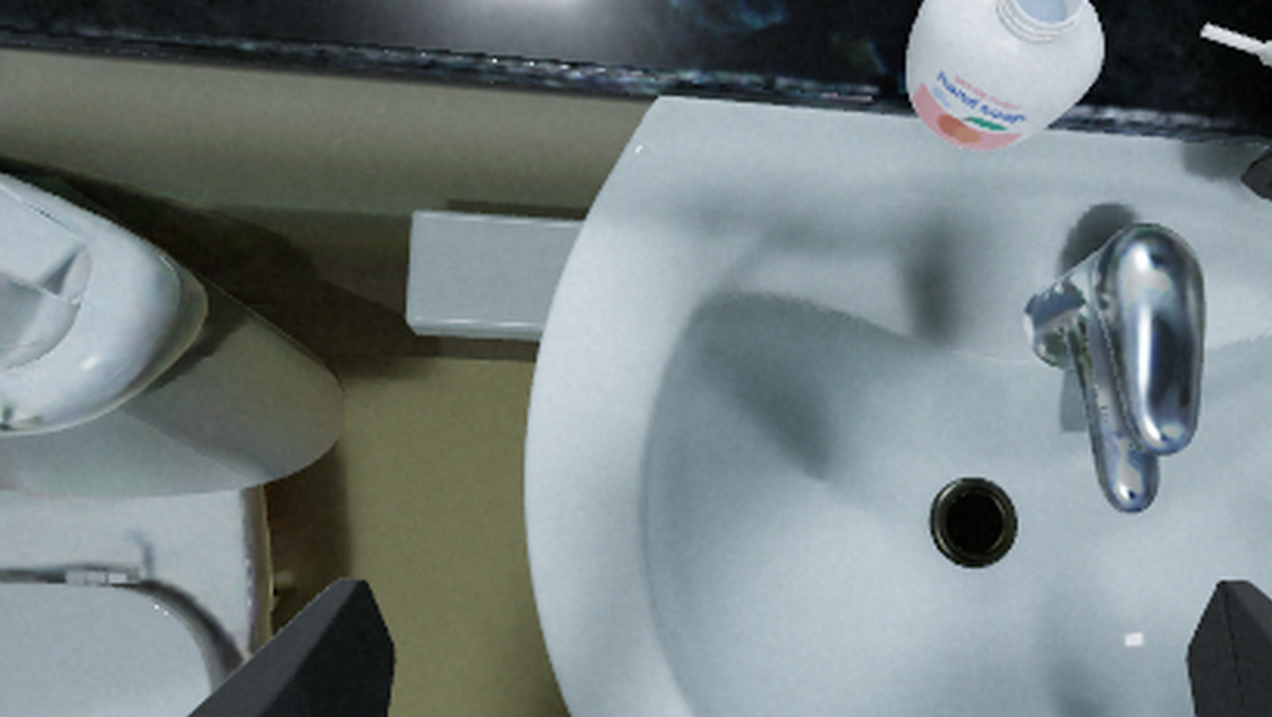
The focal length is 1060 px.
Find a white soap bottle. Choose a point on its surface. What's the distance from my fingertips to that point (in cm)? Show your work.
Where the fingertips would meet: pixel (791, 611), depth: about 11.6 cm
White soap bottle: pixel (1006, 32), depth: about 44.8 cm
Ahead = object depth - fingertip depth = 44.8 - 11.6 = 33.2 cm
Right of the fingertips: about 9.7 cm
Down from the fingertips: about -19.6 cm
Distance = sqrt(ahead^2 + right^2 + down^2) = sqrt(33.2^2 + 9.7^2 + (-19.6)^2) = 39.8 cm
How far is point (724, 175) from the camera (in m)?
0.578
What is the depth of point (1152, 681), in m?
0.711
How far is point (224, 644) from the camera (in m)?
0.843
